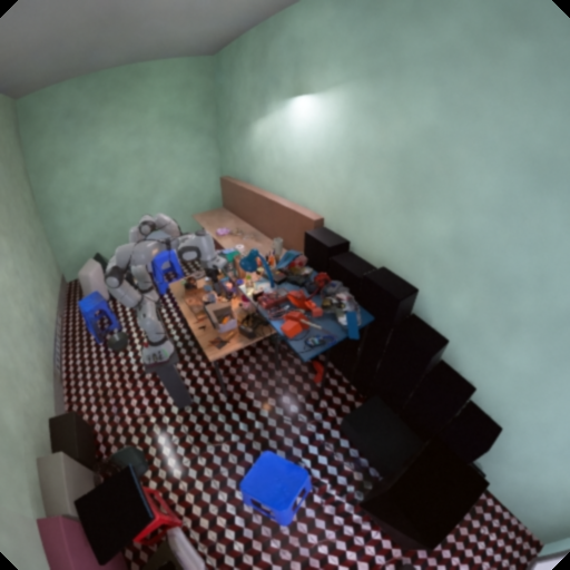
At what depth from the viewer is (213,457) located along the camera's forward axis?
155.2 centimetres

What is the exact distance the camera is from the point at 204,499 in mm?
1291

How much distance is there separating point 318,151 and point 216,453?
90.15 inches

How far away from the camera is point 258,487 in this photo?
3.502 ft

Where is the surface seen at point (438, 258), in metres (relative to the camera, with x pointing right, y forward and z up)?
(0.816, 1.271, 0.140)

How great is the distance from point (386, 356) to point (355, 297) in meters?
0.430

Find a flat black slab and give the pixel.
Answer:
(108, 523)

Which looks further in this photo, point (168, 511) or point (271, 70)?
point (271, 70)

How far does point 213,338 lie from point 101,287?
2053mm

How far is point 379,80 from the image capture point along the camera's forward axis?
113.3cm

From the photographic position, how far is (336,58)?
1.284 metres

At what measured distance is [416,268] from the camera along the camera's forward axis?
1422mm

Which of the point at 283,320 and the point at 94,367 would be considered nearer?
the point at 283,320

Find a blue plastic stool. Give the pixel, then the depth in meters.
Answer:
(269,478), 1.109 meters

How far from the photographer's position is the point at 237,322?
183.8cm

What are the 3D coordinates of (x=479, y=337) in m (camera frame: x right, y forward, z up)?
(1.027, 1.145, -0.279)

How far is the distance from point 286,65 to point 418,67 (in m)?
1.258

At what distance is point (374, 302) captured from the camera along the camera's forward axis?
5.033 ft

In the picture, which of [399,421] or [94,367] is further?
[94,367]
